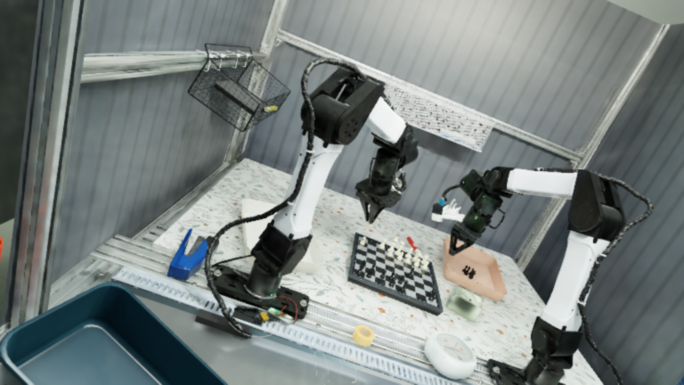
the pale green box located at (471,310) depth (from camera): 39.5 inches
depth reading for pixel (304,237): 29.8 inches
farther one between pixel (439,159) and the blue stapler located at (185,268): pixel (439,159)
